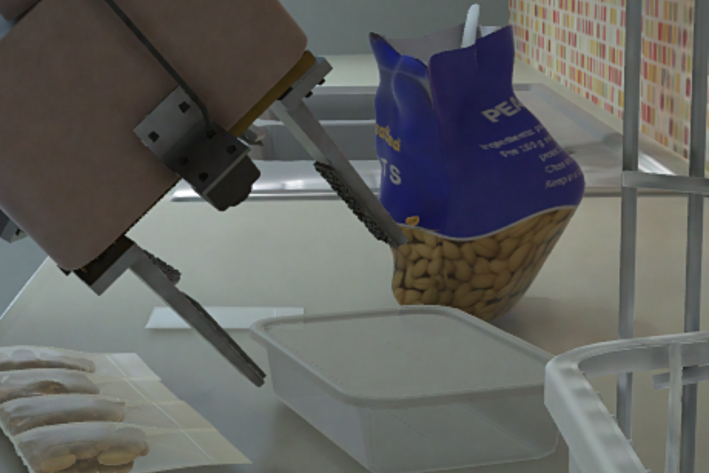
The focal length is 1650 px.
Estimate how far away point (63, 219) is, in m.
0.691
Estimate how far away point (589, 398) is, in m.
0.456
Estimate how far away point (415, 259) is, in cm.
101.7
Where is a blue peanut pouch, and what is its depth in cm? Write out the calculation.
Location: (438, 124)
Edges: (379, 183), (574, 158)
Apparent span = √((574 - 379)² + (183 - 158)²) = 197 px
Actual span ≈ 11.9 cm
Distance = focal length × actual span / apparent span = 1650 × 11.9 / 197 = 99.7 cm
